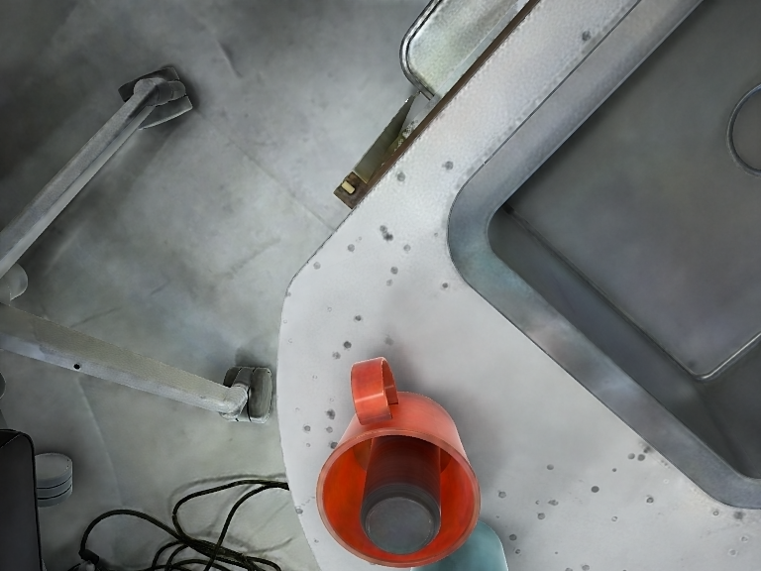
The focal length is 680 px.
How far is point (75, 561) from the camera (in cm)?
103.5
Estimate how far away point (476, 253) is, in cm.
24.9
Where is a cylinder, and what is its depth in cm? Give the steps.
Pixel: (400, 529)
Edge pixels: (362, 495), (440, 495)
Size in pixels = 440 − 362 = 78 px
Real size ≈ 2.7 cm
Depth = focal length × real size / size in pixels = 680 × 2.7 / 78 = 23.5 cm
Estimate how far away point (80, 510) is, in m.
1.002
